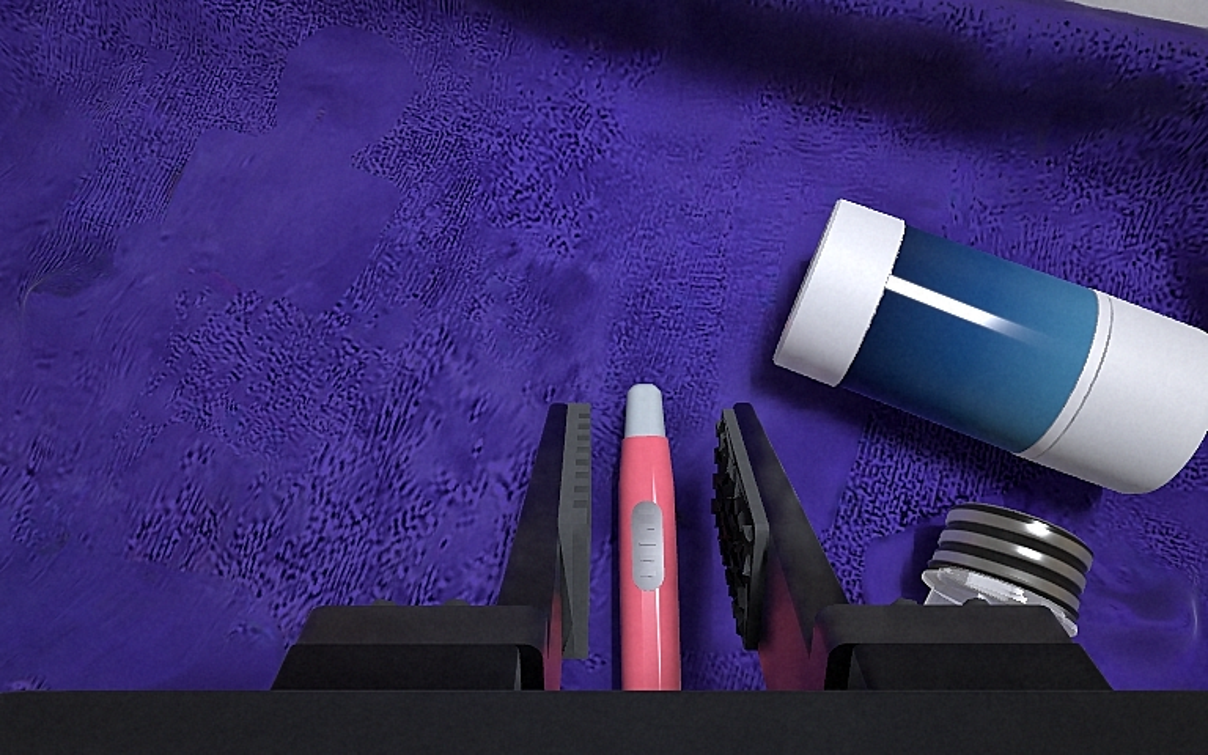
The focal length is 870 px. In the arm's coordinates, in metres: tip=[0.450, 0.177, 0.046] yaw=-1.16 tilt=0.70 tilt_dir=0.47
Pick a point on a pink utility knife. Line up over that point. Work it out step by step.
Pink utility knife: pixel (653, 472)
Going straight down, the gripper lands at: (649, 476)
Gap right in the picture ~ 0.000 m
Gap up in the picture ~ 0.001 m
Picture right, in the arm's axes = (cos(yaw), sin(yaw)) = (cos(-1.16), sin(-1.16)) = (0.399, -0.917)
Picture up, in the arm's axes = (-sin(yaw), cos(yaw)) = (0.917, 0.399)
Move = gap right * picture right + gap up * picture up = 0.000 * (0.399, -0.917) + 0.001 * (0.917, 0.399) = (0.001, 0.000) m
New position = tip + move = (0.450, 0.177) + (0.001, 0.000) = (0.451, 0.177) m
Length of the move = sqrt(0.001**2 + 0.000**2) = 0.001 m
Lined up to begin with (within 0.02 m)? 0.001 < 0.02, so yes
